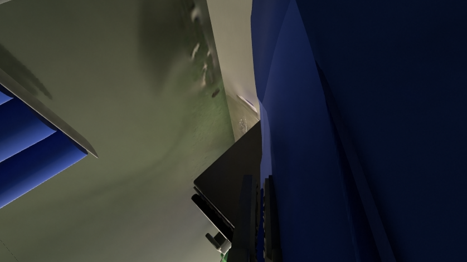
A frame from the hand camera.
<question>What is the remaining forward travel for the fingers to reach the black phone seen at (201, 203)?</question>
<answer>104 mm.</answer>
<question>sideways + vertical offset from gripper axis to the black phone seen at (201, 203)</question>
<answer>Left 72 mm; down 151 mm.</answer>
